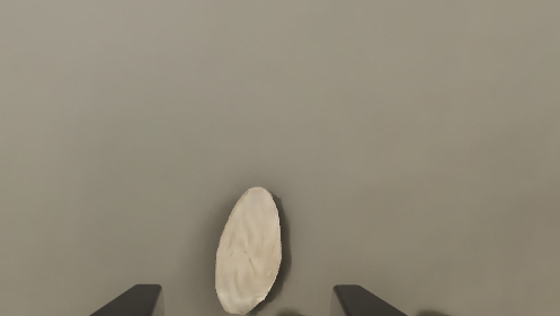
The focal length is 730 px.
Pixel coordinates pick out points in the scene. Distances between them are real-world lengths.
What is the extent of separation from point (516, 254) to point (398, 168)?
0.029 m

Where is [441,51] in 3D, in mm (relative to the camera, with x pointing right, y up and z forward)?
(31, 20, 143)

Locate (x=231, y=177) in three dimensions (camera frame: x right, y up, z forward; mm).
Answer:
(-10, -4, 145)

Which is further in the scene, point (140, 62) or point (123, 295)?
point (140, 62)

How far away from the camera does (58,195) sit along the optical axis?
146 millimetres

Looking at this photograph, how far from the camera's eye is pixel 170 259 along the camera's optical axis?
0.147 metres

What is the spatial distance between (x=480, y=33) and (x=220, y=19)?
0.163 ft

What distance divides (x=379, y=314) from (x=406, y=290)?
57 millimetres

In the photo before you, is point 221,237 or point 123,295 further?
point 221,237

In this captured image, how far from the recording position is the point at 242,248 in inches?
5.58

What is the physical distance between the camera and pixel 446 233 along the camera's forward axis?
0.480ft

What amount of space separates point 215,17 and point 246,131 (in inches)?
0.90

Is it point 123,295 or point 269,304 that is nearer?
point 123,295

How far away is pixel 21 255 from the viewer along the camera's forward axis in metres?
0.147

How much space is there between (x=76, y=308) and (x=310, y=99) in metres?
0.064

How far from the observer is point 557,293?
0.148 meters

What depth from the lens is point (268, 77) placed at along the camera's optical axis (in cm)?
14.3

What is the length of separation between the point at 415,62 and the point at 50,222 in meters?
0.079

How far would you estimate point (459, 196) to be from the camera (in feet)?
0.478

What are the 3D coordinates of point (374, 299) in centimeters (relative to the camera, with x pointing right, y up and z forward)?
(1.3, -1.9, 9.8)

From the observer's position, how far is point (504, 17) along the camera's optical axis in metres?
0.142
